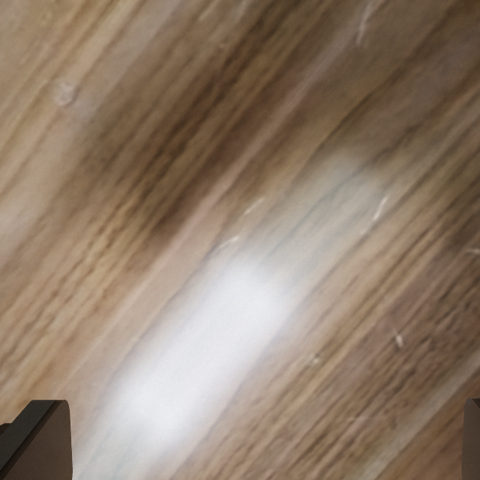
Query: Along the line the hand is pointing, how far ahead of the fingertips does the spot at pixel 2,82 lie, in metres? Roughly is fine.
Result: 0.08 metres
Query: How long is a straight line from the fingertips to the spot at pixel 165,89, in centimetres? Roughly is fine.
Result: 12 centimetres
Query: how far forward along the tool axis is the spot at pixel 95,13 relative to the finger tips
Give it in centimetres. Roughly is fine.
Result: 8 centimetres
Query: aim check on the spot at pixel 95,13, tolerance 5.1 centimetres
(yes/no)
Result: No
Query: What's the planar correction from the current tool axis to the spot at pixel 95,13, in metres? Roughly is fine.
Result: Left 0.05 metres, up 0.10 metres
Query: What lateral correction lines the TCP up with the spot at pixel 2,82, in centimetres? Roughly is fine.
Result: Left 8 centimetres
